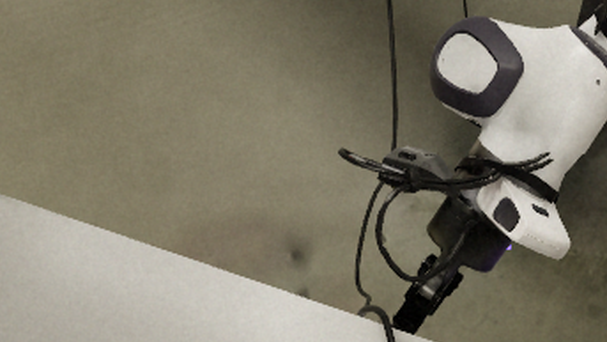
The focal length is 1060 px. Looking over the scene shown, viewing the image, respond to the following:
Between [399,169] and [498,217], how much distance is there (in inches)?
3.82

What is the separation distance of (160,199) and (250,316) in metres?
1.108

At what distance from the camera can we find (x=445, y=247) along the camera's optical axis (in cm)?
96.4

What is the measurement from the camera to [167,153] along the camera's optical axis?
2.094 metres

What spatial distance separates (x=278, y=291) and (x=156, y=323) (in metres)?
0.115

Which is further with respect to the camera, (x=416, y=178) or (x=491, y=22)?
(x=491, y=22)

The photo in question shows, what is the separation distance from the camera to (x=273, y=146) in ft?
6.829

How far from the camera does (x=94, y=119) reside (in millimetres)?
2140

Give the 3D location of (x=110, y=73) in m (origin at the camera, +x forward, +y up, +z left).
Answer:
(2.185, 0.196, 0.389)

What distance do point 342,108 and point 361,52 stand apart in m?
0.136

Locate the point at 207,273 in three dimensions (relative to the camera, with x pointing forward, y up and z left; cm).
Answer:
(99.0, -9.6, 8.9)

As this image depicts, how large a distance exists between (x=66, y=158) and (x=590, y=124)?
4.531ft

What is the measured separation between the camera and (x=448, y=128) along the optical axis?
2067mm

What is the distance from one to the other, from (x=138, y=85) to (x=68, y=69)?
15.3cm

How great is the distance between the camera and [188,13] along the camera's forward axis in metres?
2.235

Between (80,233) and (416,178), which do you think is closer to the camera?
(416,178)

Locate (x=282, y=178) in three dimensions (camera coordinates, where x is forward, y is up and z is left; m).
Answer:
(2.049, -0.014, 0.041)

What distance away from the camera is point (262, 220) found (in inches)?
79.26

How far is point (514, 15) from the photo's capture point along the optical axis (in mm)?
2170

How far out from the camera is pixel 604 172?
1.998m
